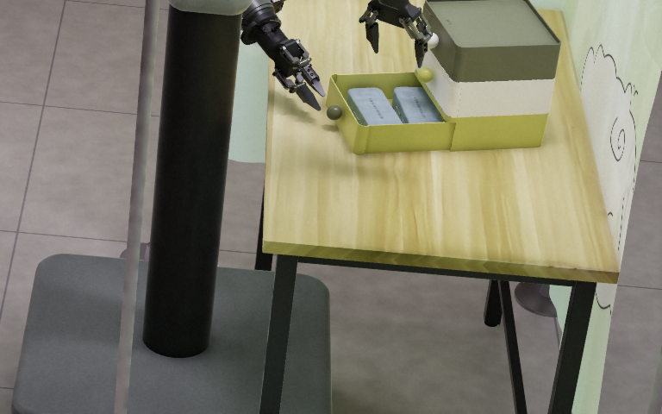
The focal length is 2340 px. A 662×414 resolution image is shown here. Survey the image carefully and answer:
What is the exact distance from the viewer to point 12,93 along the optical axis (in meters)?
5.777

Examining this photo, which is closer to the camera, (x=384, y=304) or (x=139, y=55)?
(x=384, y=304)

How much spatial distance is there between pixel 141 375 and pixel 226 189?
1197 mm

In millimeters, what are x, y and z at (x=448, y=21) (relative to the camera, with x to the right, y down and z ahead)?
(212, -335, 4216)

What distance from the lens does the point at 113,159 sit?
18.205 feet

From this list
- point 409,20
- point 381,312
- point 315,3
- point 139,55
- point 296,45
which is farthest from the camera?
point 139,55

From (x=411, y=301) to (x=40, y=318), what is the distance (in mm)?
1001

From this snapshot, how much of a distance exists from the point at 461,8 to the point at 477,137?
244 millimetres

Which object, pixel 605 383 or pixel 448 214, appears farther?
pixel 605 383

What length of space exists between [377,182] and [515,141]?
0.304 meters

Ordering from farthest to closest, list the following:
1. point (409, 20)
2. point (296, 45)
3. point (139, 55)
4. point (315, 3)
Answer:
point (139, 55) → point (315, 3) → point (296, 45) → point (409, 20)

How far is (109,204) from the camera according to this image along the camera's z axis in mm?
5370

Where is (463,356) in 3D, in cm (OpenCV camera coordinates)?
(28.2, 31.9, 499.0)

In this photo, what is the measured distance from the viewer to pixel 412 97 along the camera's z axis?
14.117 ft

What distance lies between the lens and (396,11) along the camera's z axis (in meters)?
3.948

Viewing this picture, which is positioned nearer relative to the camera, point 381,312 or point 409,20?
point 409,20

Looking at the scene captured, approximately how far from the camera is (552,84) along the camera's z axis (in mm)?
4206

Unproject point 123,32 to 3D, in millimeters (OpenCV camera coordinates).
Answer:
(-544, -458, 6132)

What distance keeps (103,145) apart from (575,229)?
1859 millimetres

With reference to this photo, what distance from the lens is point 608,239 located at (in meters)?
4.012

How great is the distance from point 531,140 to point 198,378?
761 millimetres

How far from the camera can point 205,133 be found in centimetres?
416.9

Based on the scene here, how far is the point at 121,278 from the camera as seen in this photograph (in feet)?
15.186
